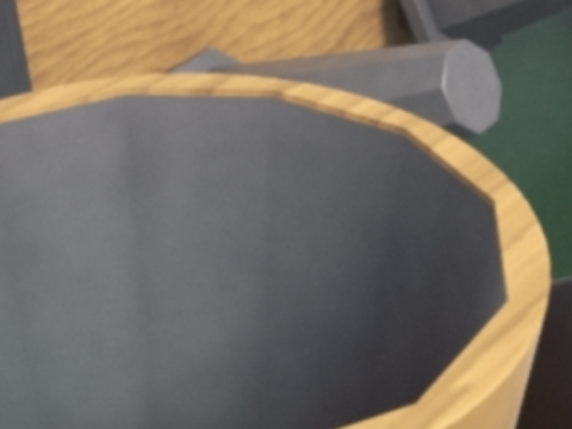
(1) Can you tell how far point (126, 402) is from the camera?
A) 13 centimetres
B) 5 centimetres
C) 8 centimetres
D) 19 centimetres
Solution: A
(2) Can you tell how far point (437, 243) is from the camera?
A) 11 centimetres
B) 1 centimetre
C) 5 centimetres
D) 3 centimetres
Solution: A
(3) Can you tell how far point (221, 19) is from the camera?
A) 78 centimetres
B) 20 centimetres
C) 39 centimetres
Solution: C
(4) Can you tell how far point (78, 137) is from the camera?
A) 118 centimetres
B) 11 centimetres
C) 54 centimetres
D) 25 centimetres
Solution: B
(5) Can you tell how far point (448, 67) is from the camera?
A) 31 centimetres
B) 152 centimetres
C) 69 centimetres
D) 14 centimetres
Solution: A
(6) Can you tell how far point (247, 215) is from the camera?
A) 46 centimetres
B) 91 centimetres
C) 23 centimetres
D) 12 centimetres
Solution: D
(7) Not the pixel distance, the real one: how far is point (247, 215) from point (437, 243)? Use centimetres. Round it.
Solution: 2 centimetres
